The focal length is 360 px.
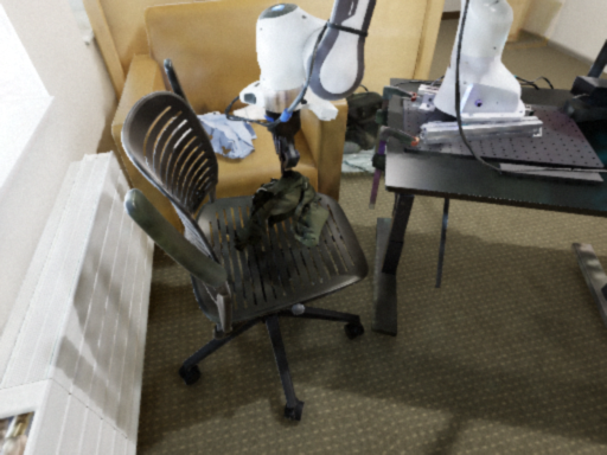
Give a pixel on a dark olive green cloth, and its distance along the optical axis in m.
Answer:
(305, 225), 0.919 m

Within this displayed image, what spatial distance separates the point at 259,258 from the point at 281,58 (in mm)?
583

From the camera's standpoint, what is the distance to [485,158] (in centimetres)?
88.2

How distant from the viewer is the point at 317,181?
4.778 ft

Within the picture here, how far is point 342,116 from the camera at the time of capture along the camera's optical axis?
4.173 feet

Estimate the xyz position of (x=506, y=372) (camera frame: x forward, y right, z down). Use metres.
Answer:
(1.259, 0.707, 0.505)

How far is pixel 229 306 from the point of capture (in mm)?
786

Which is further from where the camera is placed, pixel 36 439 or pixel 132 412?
pixel 132 412

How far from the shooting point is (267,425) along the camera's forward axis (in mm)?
1144

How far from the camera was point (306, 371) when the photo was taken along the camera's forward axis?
1268 millimetres

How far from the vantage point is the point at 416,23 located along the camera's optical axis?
6.261ft

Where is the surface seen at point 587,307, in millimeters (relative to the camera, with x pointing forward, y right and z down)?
(1444, 1132, 319)

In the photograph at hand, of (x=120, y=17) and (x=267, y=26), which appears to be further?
(x=120, y=17)

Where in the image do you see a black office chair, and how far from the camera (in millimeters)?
(215, 277), 674 millimeters

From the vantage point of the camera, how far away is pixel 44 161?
101.4 cm

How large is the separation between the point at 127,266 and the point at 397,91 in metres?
0.992

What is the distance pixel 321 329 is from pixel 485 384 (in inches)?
23.09

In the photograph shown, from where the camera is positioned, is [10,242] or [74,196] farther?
[74,196]

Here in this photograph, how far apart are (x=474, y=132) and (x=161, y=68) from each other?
4.245 ft
